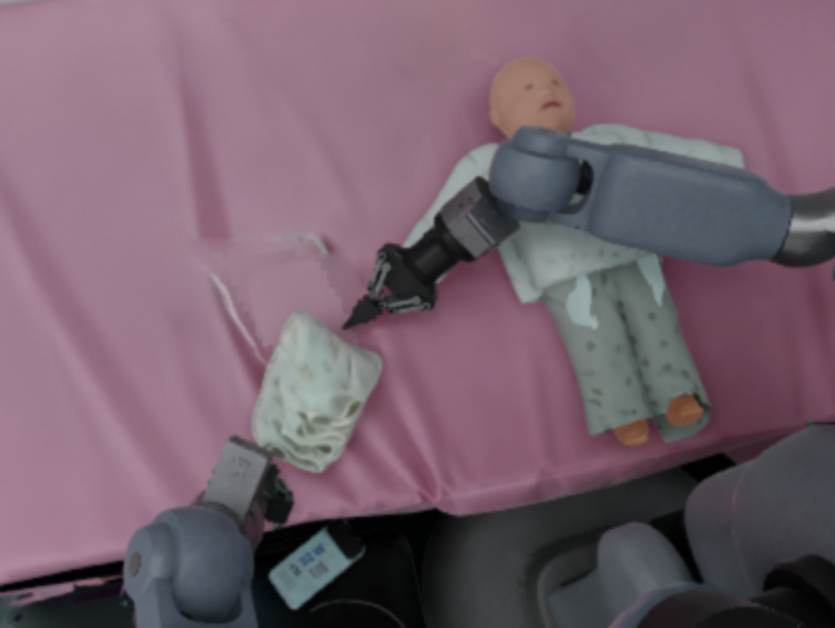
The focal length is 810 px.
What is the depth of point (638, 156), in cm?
81.1
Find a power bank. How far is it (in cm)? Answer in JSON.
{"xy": [334, 557], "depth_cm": 123.8}
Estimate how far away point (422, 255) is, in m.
0.918
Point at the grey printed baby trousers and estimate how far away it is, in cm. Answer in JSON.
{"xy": [615, 358], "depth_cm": 95.7}
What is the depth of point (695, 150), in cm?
106.5
